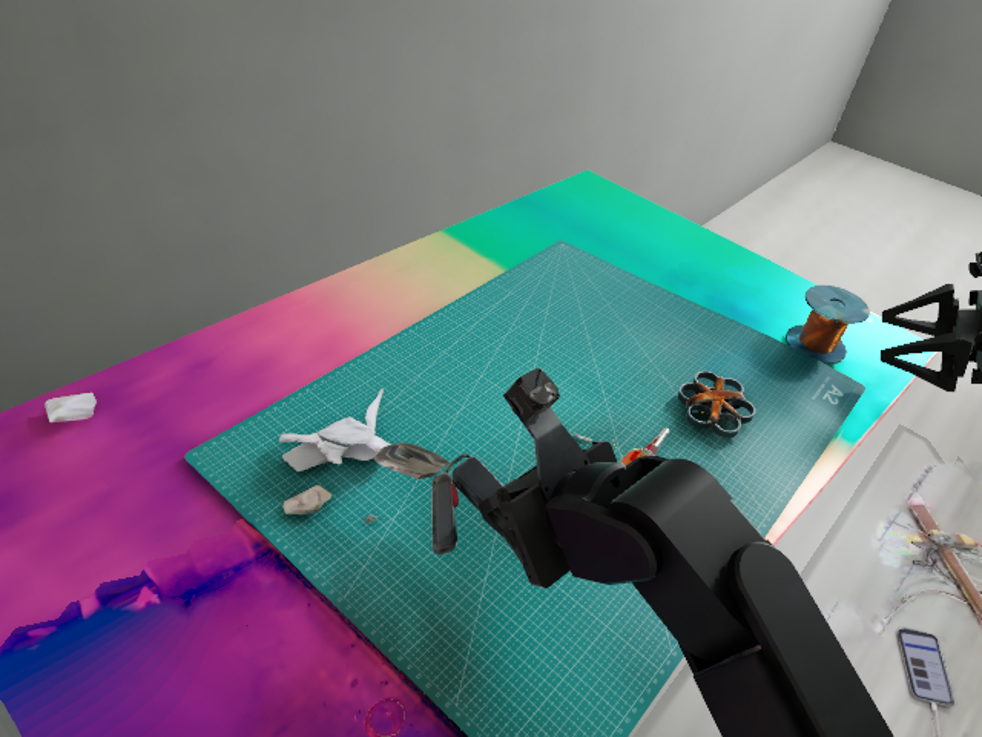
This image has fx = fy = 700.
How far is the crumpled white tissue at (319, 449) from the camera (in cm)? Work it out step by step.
Real size ≈ 8.8 cm
Edge pixels: (288, 464), (375, 424)
Size in the image = √((375 − 288)² + (464 − 424)²) = 96 px
Distance from the camera = focal length × real size / size in the image = 700 × 8.8 / 96 = 64.2 cm
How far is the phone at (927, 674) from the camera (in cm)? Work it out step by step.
Real size ≈ 14.6 cm
Edge pixels: (916, 631), (934, 701)
Size in the image = √((934 − 916)² + (701 − 631)²) = 72 px
Distance from the camera = focal length × real size / size in the image = 700 × 14.6 / 72 = 141.9 cm
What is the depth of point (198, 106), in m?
0.97
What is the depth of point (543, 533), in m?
0.48
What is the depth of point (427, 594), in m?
0.58
